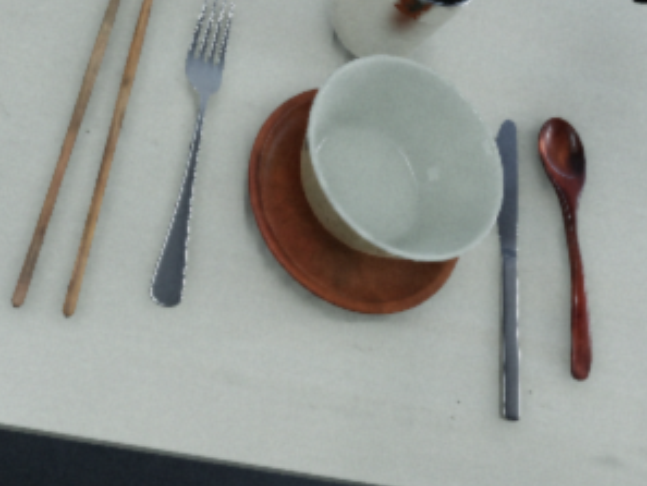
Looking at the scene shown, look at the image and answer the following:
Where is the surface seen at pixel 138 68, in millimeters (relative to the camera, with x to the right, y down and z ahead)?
(-112, -106, 486)

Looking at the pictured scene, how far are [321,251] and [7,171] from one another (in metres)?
0.19

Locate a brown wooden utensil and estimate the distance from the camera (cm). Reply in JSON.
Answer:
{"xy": [88, 75], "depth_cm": 46.2}

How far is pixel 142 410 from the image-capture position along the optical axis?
428 mm

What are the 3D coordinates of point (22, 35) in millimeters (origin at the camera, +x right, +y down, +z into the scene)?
(-175, -121, 457)

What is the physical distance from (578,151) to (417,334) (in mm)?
200

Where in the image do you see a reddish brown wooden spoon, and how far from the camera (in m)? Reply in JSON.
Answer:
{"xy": [556, 144], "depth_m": 0.621}

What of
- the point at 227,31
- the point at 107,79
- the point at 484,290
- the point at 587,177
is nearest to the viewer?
the point at 107,79

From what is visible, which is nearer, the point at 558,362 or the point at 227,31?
the point at 227,31

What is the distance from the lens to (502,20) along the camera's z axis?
25.35 inches

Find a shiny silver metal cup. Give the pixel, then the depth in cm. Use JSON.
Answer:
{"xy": [399, 1], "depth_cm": 50.4}

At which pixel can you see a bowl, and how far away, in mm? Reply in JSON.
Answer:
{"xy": [388, 181], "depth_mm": 525}

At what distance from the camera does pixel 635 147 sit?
0.67 metres

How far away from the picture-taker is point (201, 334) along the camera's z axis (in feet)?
1.50

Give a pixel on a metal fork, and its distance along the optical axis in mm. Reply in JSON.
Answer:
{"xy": [194, 70], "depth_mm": 500}

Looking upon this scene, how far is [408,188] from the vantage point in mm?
530

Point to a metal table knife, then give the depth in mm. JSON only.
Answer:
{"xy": [506, 144], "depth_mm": 603}

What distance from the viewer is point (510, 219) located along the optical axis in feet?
1.91

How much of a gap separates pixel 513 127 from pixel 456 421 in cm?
21.8

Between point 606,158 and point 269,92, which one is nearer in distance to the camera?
point 269,92

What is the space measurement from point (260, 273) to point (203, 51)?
0.14 m

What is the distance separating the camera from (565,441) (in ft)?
1.80

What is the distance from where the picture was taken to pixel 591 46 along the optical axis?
68.0 centimetres
